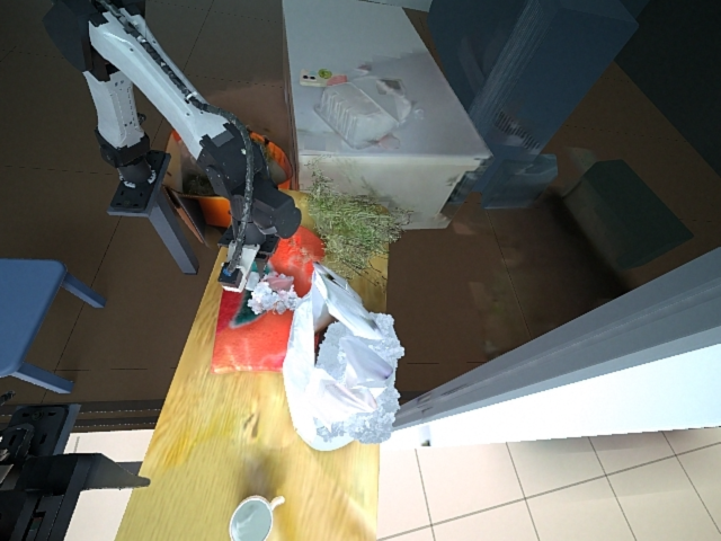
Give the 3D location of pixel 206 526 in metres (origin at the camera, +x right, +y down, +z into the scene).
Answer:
(-0.236, 0.394, 0.476)

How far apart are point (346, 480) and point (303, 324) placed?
28.1cm

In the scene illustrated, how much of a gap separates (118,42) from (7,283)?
76.3 centimetres

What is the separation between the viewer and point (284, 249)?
2.413 ft

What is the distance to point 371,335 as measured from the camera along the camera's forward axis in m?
0.549

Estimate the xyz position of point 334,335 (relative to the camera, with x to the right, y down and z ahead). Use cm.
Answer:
(-5.1, 12.4, 59.2)

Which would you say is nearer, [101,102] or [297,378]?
[297,378]

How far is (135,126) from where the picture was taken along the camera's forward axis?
0.608 m

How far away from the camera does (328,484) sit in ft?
1.737

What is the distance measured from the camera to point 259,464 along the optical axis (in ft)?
1.729

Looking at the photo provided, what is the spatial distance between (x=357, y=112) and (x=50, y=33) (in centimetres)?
66.3

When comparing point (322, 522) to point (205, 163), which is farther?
point (322, 522)

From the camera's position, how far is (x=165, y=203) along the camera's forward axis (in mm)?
850

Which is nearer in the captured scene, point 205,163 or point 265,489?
point 205,163

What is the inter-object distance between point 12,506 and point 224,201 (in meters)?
0.901

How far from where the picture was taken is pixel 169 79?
1.357 ft

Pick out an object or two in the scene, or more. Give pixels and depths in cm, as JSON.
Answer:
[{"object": "stool", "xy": [42, 285], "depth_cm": 78.2}, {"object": "clear plastic container", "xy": [340, 109], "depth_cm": 94.1}]

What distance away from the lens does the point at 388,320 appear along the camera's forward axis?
1.953 ft
